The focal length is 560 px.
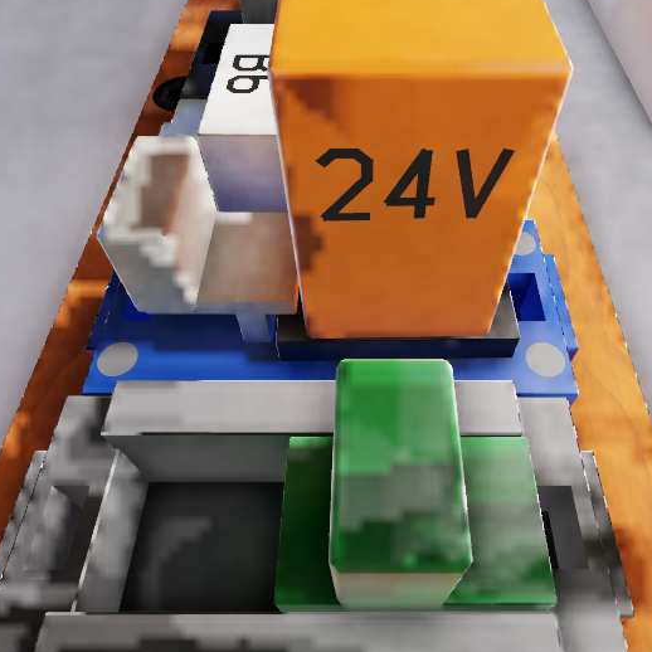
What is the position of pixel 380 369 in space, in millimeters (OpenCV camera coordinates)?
(6, 4, 57)

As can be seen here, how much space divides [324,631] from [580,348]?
7.8 centimetres

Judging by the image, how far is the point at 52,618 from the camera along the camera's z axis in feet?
0.221

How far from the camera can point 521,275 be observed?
0.096 meters

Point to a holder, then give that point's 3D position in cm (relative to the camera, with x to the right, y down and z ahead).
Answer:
(232, 563), at (-1.3, 3.4, 8.7)

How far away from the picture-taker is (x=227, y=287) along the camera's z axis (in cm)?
8.3

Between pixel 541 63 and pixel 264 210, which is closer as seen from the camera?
pixel 541 63

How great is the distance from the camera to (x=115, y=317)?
95 millimetres

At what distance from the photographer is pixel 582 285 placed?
0.405ft

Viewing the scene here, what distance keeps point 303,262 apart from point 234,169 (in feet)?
0.123

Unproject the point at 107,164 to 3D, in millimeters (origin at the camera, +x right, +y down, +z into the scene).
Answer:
(-64, -48, 167)

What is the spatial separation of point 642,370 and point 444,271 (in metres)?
0.077

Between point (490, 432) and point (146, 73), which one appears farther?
point (146, 73)

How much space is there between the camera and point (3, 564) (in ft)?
0.250

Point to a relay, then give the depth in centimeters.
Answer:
(365, 45), 4.8 centimeters

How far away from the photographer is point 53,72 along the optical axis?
0.194 metres

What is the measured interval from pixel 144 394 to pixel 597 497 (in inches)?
2.47

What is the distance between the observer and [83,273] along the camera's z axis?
0.133m
